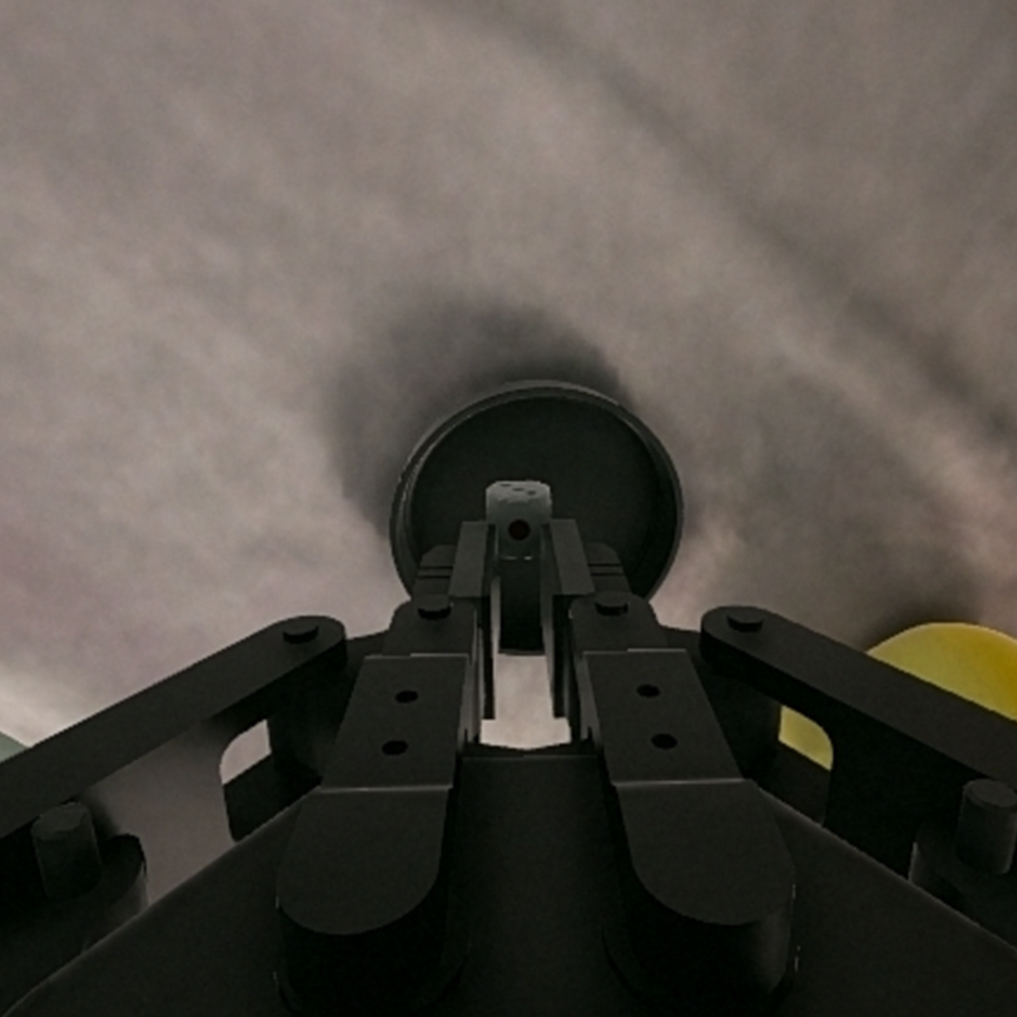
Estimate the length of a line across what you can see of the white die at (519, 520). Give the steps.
Real size ≈ 1.5 cm
Edges: (519, 481), (519, 559)
Apparent size = 559 - 481 = 78 px
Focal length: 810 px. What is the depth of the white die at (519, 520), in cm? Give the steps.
Depth = focal length · real size / apparent size = 810 · 1.5 / 78 = 15.6 cm
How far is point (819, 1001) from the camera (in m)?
0.059
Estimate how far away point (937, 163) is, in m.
0.213
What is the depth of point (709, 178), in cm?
20.5
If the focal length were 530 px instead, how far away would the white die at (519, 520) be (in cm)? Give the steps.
Depth = focal length · real size / apparent size = 530 · 1.5 / 78 = 10.2 cm
